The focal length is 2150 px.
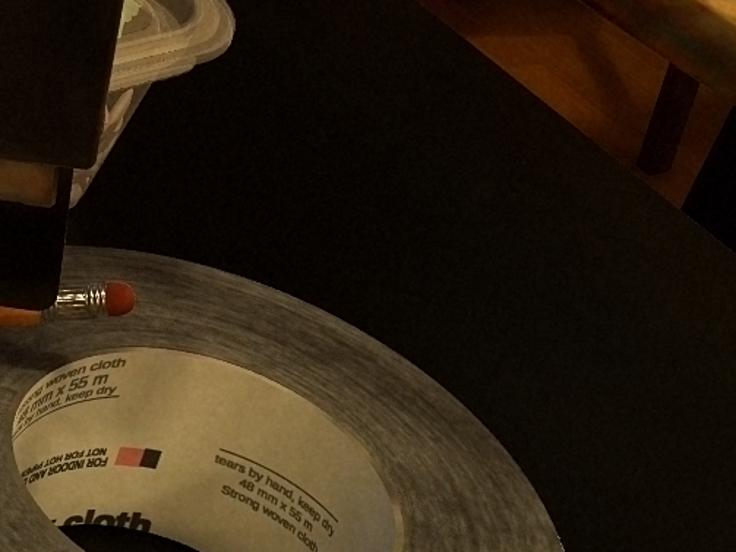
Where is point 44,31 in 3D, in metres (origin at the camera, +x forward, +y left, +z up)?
(0.312, 0.047, 0.036)

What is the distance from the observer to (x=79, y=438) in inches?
17.60

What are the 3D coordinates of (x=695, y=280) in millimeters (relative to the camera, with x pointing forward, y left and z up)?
(653, -97, -1)

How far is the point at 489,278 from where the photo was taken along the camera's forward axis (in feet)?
2.01

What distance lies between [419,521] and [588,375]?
17.1cm

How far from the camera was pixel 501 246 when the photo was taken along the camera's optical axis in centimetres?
63.0

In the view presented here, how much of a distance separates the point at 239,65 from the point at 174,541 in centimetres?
23.3

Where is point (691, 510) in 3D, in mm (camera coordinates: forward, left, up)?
(552, -81, -59)

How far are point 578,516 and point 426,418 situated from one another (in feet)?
0.29

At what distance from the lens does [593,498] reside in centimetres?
54.1

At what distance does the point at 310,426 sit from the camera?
1.464ft

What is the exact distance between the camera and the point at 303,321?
1.556 ft

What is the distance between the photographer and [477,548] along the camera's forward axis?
427 millimetres

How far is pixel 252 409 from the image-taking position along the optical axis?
0.45 metres

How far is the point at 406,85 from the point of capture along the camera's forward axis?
69.6cm
